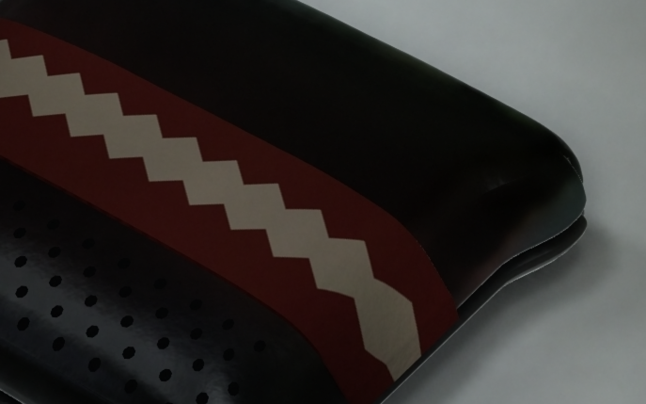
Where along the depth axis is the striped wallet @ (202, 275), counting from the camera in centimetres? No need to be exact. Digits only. 47
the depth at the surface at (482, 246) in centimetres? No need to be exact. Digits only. 48
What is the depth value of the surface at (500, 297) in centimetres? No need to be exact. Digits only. 50
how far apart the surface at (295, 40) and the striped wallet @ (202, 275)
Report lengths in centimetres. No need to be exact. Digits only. 5
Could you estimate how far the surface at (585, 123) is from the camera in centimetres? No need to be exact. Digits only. 53
